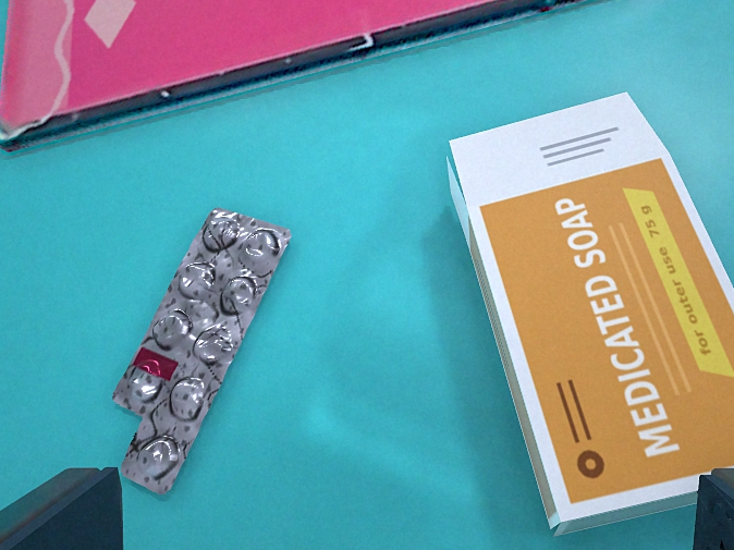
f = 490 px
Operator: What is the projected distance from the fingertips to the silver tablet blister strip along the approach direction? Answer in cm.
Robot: 9.0cm
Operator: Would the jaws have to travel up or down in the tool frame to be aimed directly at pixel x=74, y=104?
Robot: up
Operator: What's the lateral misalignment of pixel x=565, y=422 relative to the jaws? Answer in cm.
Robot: right 3.8cm
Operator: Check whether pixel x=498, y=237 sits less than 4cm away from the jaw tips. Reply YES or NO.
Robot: NO
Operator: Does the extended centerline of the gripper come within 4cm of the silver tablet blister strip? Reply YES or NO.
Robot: NO
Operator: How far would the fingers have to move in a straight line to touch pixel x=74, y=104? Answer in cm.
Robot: 22.4cm
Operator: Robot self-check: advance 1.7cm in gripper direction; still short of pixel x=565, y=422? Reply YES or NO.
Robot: YES
